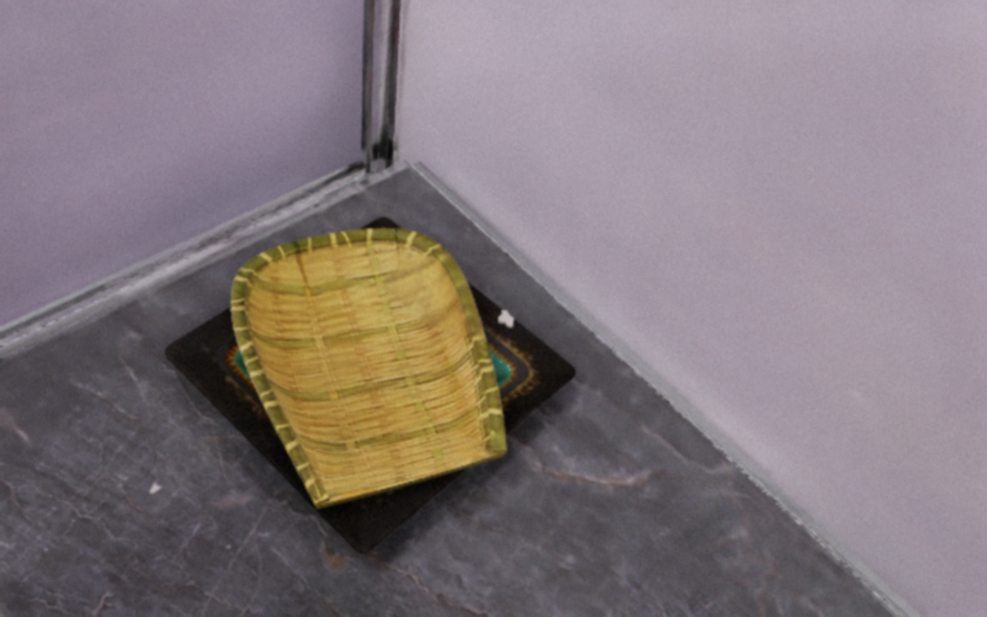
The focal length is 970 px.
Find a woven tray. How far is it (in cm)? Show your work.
Pixel: (363, 400)
Endpoints: (256, 390), (482, 325)
Apparent size = sqrt((482 - 256)^2 + (390 - 325)^2) = 235 px
Physical size ≈ 16.2 cm
Depth = focal length * physical size / apparent size = 970 * 16.2 / 235 = 66.9 cm
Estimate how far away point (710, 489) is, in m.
0.680
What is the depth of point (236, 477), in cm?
63.7
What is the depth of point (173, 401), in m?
0.667
